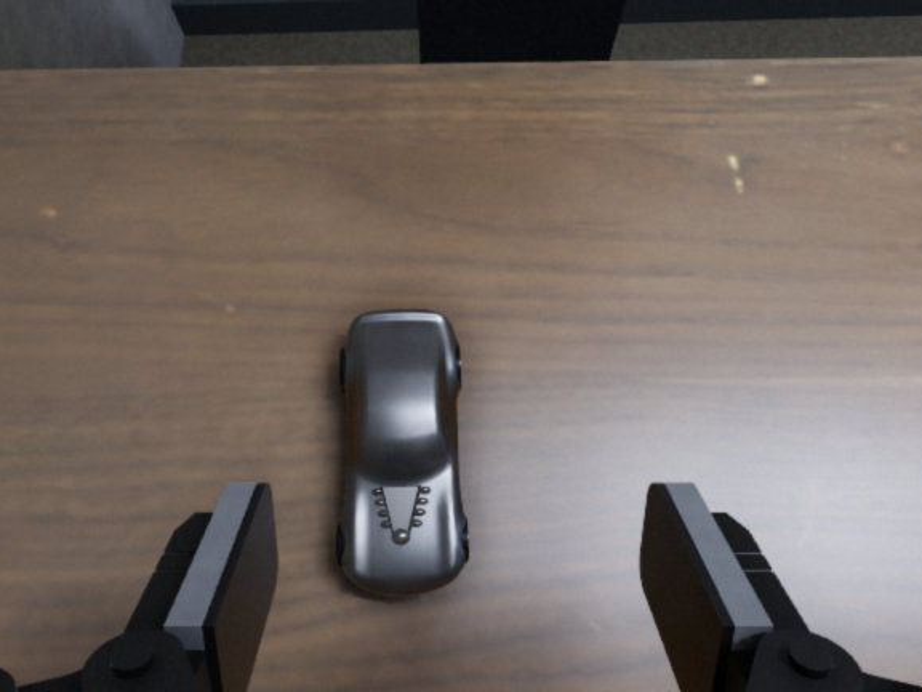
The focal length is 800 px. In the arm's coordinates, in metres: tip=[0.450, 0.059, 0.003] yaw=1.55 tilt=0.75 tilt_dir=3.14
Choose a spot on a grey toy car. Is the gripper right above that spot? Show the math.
Grey toy car: at (404, 489)
Where the gripper would land: (456, 556)
Offset right in the picture: about -0.012 m
Offset up in the picture: about 0.016 m
Picture right, in the arm's axes = (cos(yaw), sin(yaw)) = (cos(1.55), sin(1.55)) = (0.021, 1.000)
Picture up, in the arm's axes = (-sin(yaw), cos(yaw)) = (-1.000, 0.021)
Move = offset right * picture right + offset up * picture up = -0.012 * (0.021, 1.000) + 0.016 * (-1.000, 0.021) = (-0.016, -0.012) m
Target = tip + move = (0.450, 0.059) + (-0.016, -0.012) = (0.434, 0.047) m
Distance to move = sqrt((-0.016)^2 + (-0.012)^2) = 0.02000 m
Lined up (within 0.02 m)? 0.02000 >= 0.02, so no
